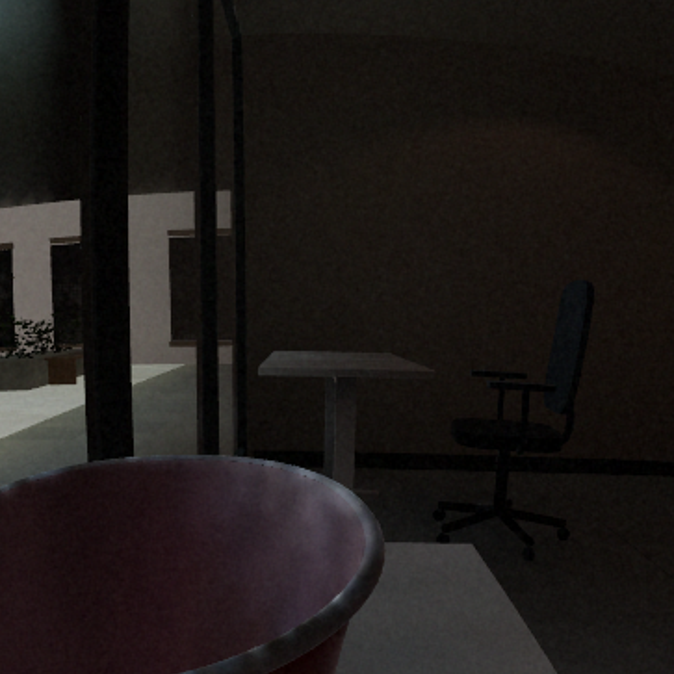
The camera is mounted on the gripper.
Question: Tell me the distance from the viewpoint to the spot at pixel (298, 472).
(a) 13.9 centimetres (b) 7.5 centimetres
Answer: (a) 13.9 centimetres

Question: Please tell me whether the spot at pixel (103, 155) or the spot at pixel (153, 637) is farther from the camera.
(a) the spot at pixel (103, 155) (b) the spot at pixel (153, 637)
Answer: (a) the spot at pixel (103, 155)

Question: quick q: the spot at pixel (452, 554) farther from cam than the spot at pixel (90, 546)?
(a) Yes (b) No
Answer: (a) Yes

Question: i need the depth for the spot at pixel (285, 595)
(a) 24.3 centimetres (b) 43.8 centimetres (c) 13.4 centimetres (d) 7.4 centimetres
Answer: (c) 13.4 centimetres

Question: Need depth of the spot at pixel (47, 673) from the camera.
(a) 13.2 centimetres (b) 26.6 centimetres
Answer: (a) 13.2 centimetres

